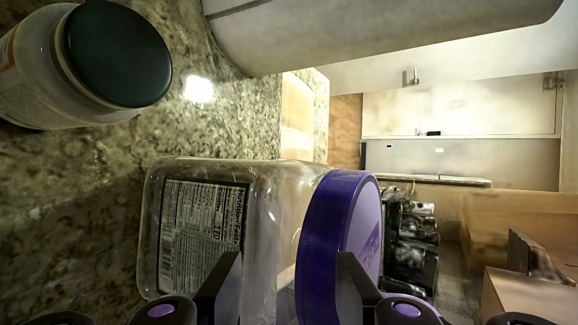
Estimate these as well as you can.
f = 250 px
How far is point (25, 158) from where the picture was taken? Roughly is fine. about 0.15 meters
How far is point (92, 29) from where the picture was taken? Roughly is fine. about 0.09 meters
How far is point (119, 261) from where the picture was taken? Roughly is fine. about 0.20 meters
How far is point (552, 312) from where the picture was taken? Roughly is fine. about 1.04 meters
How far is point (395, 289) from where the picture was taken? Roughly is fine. about 1.59 meters
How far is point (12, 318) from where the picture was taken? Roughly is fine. about 0.15 meters
